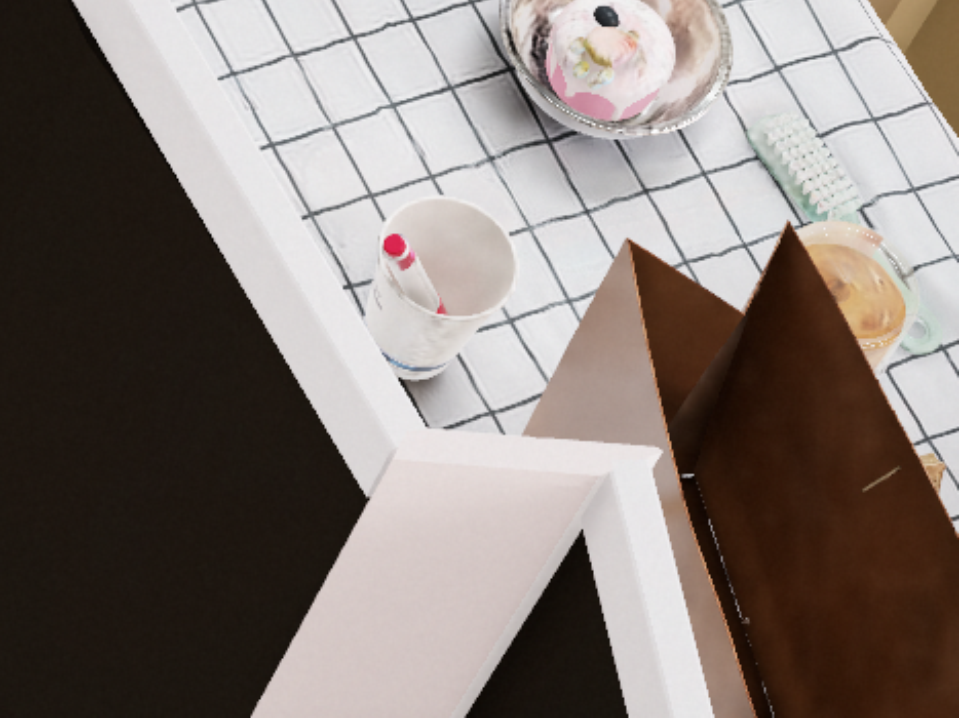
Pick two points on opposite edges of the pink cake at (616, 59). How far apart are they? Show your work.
Physical span ≈ 6.9 cm
Opposite edges: (552, 27), (664, 83)
Span in the image = sqrt((664 - 552)^2 + (83 - 27)^2) = 125 px
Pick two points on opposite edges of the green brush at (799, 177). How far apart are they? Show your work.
Physical span ≈ 3.0 cm
Opposite edges: (784, 189), (827, 157)
Span in the image = sqrt((827 - 784)^2 + (189 - 157)^2) = 54 px
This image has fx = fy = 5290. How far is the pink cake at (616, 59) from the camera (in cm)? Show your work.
Distance from the camera = focal length * physical span / span in the image = 5290 * 6.9 / 125 = 292.0 cm
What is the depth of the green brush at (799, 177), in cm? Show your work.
Distance from the camera = focal length * physical span / span in the image = 5290 * 3.0 / 54 = 293.9 cm
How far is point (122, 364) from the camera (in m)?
1.67
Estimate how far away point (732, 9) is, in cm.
299.9
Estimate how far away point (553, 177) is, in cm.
290.9
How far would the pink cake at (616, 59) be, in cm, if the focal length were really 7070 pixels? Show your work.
Distance from the camera = focal length * physical span / span in the image = 7070 * 6.9 / 125 = 390.3 cm
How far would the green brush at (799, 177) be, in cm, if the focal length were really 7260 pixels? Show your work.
Distance from the camera = focal length * physical span / span in the image = 7260 * 3.0 / 54 = 403.3 cm
